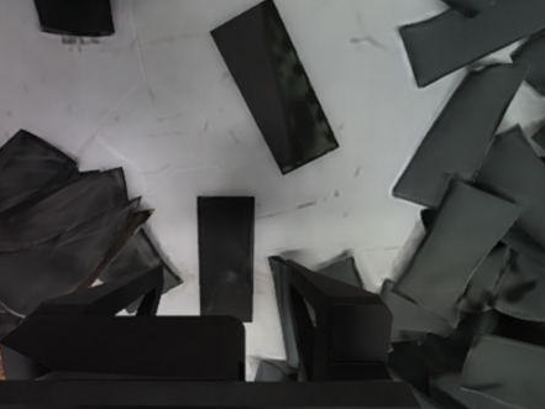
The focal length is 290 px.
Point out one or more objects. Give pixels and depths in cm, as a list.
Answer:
- black strip (235, 256): 24.5 cm

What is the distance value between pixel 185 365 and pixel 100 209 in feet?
0.559

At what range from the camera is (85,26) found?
174mm

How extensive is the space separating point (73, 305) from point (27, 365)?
0.70 inches

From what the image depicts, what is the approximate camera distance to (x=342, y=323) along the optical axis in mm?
102

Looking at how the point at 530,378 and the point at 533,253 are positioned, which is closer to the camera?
the point at 530,378

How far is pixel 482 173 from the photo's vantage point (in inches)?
8.91

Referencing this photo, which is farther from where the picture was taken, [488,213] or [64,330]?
[488,213]

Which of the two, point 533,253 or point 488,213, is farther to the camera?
point 533,253

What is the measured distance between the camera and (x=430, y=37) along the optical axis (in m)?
0.194

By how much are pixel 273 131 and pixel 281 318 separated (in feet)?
0.529

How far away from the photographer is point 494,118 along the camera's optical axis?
8.32 inches

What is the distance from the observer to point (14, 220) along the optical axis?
182mm

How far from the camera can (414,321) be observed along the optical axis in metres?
0.274

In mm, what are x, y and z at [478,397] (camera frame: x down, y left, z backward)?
(129, -139, -236)

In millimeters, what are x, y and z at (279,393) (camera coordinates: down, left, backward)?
(42, -1, -74)

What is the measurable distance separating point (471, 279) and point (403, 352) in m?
0.089

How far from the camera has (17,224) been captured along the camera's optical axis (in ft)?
0.600
